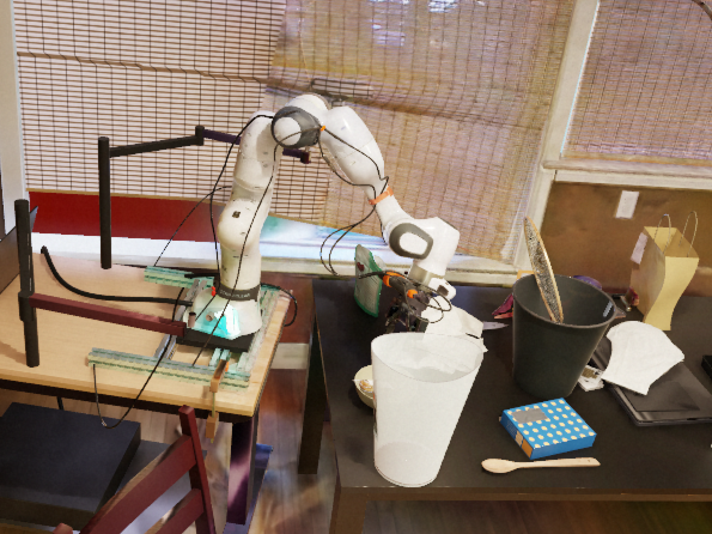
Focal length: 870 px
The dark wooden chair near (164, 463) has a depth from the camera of one hundred sixty-eight centimetres.
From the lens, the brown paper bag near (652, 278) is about two hundred seventy-six centimetres away.
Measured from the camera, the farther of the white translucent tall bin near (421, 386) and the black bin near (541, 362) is the black bin.
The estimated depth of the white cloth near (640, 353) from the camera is two hundred fifty-two centimetres.
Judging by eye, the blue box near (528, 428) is two hundred twenty-one centimetres from the camera.
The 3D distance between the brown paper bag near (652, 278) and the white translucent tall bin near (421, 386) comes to one hundred twenty-one centimetres.
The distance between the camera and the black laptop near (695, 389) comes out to two hundred forty-eight centimetres.
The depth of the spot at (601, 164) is three hundred thirty-five centimetres.
